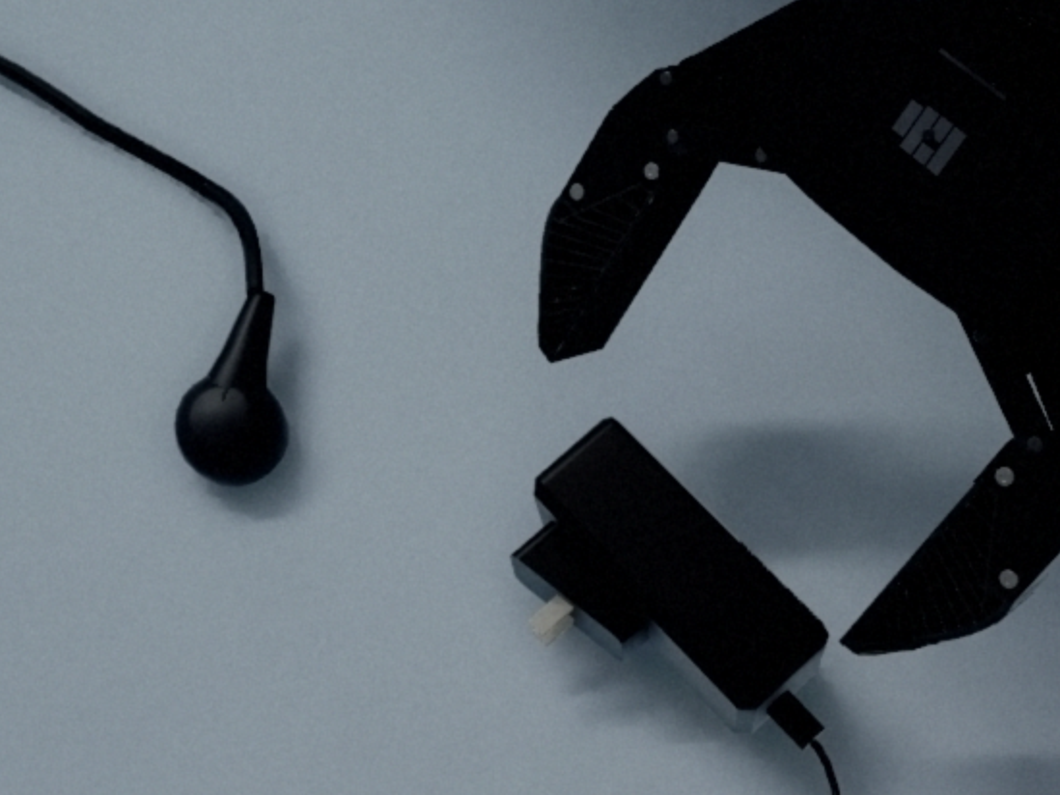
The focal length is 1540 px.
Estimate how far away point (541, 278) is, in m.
0.425
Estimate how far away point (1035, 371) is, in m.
0.350
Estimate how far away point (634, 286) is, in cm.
43.1
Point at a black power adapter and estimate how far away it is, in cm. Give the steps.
Pixel: (674, 560)
Opposite edges: (534, 485), (768, 718)
Size in pixels = √((768 − 534)² + (718 − 485)²) = 330 px
Physical size ≈ 8.9 cm
Distance = focal length × physical size / size in pixels = 1540 × 8.9 / 330 = 41.5 cm
